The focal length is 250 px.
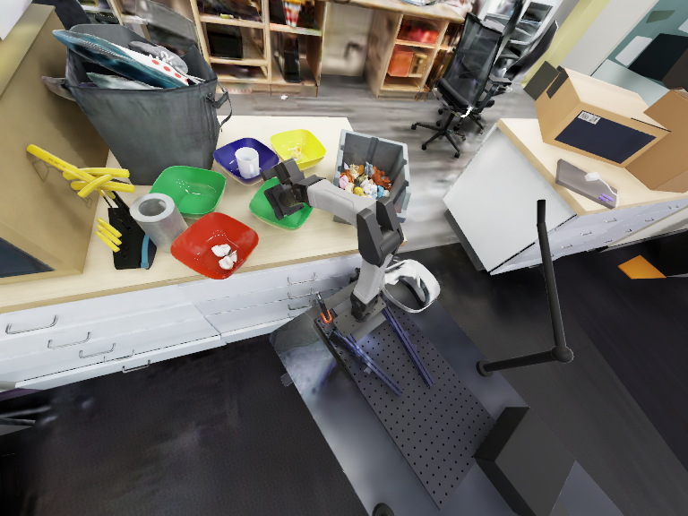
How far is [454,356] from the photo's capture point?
88.2 cm

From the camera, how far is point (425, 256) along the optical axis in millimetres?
2078

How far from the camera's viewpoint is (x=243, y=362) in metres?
1.424

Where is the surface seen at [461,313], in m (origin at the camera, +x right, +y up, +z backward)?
(0.891, -0.417, -1.867)

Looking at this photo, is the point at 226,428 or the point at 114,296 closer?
the point at 114,296

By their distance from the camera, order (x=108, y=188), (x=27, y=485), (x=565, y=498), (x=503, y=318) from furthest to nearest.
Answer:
1. (x=503, y=318)
2. (x=27, y=485)
3. (x=565, y=498)
4. (x=108, y=188)

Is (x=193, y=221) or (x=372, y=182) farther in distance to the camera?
(x=372, y=182)

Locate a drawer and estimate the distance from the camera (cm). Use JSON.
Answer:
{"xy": [350, 262], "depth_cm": 96.5}

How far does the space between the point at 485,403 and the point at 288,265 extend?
2.645ft

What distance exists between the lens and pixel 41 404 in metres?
1.174

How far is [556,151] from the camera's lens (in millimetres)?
1575

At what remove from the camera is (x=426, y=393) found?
79.0 cm

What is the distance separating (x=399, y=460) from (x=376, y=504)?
116 millimetres

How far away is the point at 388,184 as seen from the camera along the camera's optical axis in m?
1.026

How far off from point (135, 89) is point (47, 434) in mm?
1560

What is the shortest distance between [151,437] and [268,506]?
64.4 centimetres

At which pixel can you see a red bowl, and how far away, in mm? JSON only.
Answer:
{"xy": [223, 225], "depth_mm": 794}

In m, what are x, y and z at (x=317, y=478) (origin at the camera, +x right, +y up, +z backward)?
(-0.131, -1.098, -1.228)

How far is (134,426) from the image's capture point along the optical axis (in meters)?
1.197
